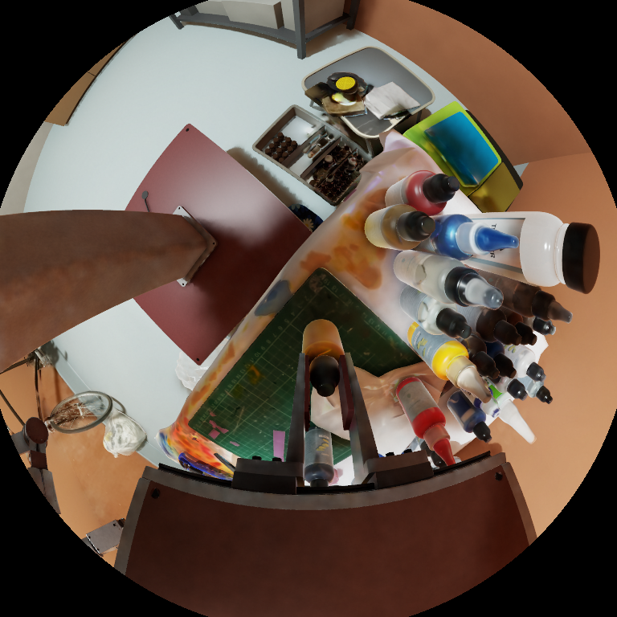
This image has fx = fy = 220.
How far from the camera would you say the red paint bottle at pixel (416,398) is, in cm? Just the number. 19.9
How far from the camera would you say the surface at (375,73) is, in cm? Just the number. 43.6
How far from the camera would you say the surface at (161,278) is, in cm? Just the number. 44.0
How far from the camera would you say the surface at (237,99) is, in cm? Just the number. 65.2
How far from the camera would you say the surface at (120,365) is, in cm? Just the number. 108.9
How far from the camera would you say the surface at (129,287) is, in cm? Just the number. 32.8
